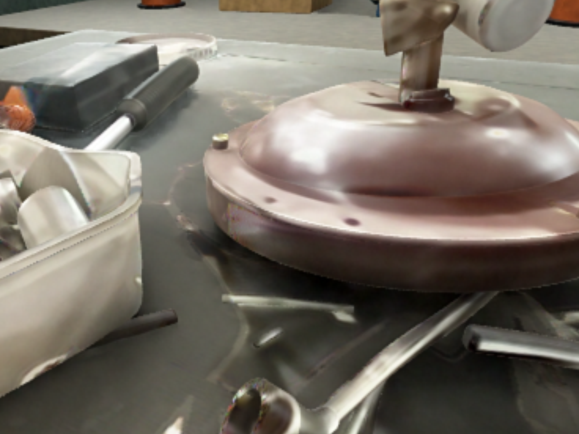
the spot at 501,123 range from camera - 0.216 meters
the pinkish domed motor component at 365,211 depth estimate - 0.176 meters
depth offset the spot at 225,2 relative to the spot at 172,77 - 0.658 meters
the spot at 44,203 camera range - 0.185 meters
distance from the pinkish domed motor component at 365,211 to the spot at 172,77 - 0.290 meters
